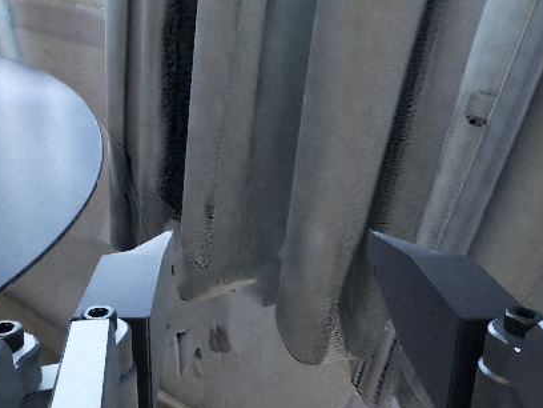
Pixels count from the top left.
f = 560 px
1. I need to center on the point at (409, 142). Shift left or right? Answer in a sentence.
The point at (409, 142) lies to the gripper's right.
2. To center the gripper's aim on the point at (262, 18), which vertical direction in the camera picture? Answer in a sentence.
In the wrist camera frame, the gripper points at the point at (262, 18) by going up.
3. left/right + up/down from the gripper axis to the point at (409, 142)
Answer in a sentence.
The in-plane displacement from the gripper axis to the point at (409, 142) amounts to 16.7 centimetres to the right and 4.5 centimetres down.
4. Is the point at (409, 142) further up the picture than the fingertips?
Yes.
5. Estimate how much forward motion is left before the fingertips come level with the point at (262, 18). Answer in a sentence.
In the gripper's forward direction, the gap from the tips to the point at (262, 18) measures 44.1 centimetres.
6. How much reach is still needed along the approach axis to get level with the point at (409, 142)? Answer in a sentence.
Along where the gripper points, the separation between its tips and the point at (409, 142) is 37.2 centimetres.
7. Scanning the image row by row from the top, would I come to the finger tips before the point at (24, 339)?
Yes.
